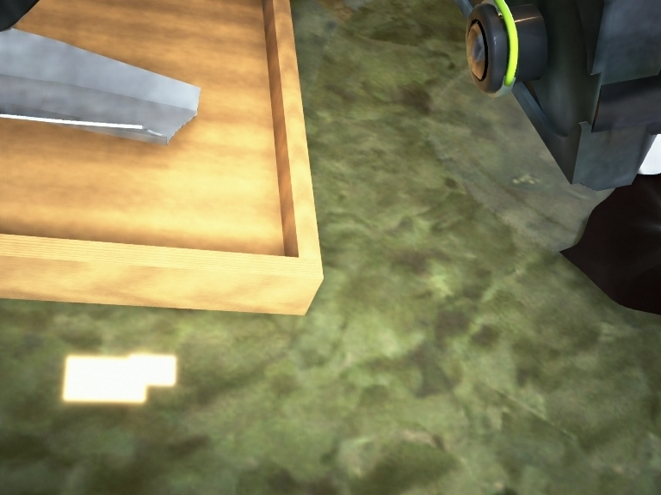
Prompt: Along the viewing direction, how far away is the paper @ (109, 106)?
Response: About 28.7 cm

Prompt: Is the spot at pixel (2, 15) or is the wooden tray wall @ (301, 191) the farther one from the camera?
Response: The wooden tray wall @ (301, 191)

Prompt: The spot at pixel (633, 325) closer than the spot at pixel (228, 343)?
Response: No

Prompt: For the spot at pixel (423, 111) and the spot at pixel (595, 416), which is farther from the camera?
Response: The spot at pixel (423, 111)

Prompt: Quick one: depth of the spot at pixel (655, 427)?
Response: About 29.9 cm

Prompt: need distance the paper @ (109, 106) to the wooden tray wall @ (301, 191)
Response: About 7.9 cm

